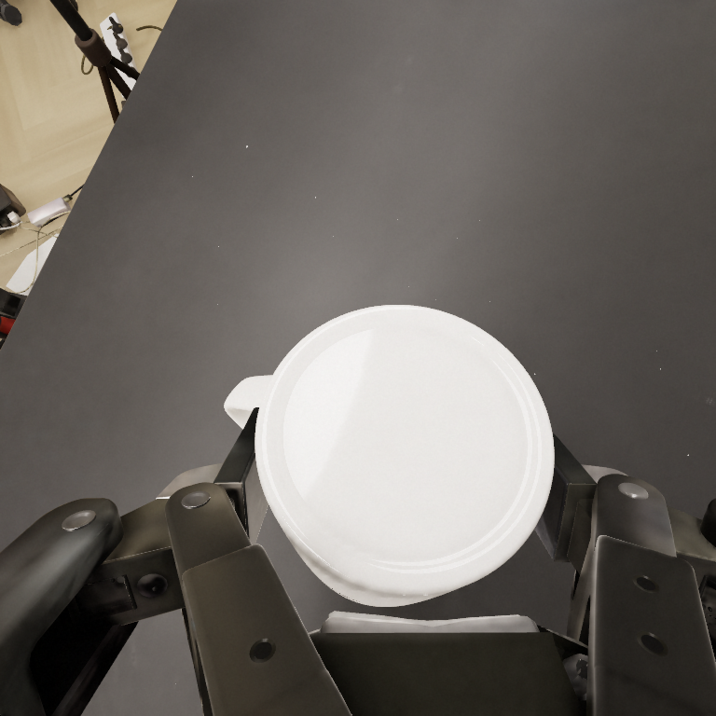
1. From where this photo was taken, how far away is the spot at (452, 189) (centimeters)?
Roughly 29.4 cm from the viewpoint.
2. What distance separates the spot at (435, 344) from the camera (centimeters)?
It's roughly 10.4 cm from the lens.
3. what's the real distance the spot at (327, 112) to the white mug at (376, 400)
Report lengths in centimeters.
30.3 cm
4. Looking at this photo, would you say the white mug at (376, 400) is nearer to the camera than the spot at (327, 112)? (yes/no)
Yes.
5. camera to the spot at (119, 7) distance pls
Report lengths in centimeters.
The camera is 137.4 cm from the spot at (119, 7).
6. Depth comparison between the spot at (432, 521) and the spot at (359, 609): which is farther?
the spot at (359, 609)
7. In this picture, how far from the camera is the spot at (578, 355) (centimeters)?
I'd estimate 26.1 cm.
